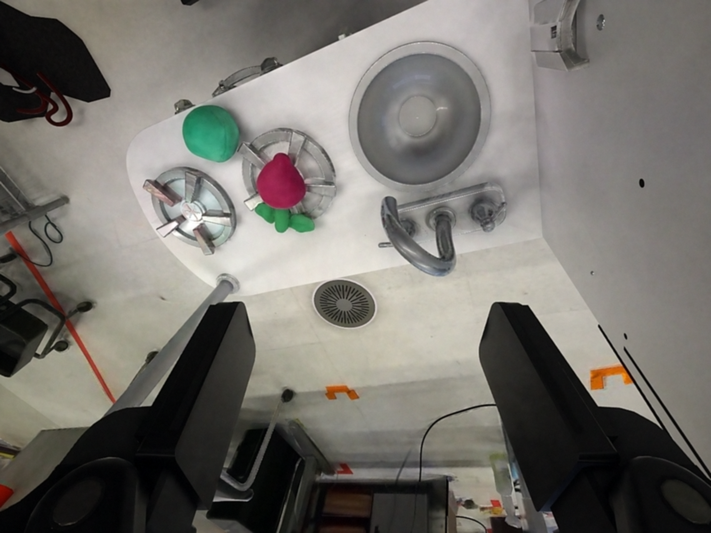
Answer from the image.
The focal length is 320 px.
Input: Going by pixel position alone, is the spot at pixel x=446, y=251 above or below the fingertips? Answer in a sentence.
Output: The spot at pixel x=446, y=251 appears above the fingertips in the photo.
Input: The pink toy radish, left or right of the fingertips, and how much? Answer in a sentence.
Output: Seen from the wrist camera, the pink toy radish is offset from the fingertips by 9.5 centimetres left.
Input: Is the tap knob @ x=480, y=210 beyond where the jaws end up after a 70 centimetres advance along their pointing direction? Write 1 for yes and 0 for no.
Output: 0
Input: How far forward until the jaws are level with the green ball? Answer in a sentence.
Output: The approach-axis offset between the TCP and the green ball is 33.8 centimetres.
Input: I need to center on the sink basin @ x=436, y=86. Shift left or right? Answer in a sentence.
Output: Relative to the gripper, the sink basin is on the right.
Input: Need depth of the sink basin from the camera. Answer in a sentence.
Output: The photo places the sink basin at a depth of 40.2 centimetres.
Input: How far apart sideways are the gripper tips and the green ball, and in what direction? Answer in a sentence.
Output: The left/right gap between the gripper fingers and the green ball measures 16.9 centimetres left.
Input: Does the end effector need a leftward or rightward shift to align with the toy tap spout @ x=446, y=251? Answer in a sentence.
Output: Aligning the TCP with the toy tap spout requires a shift to the right.
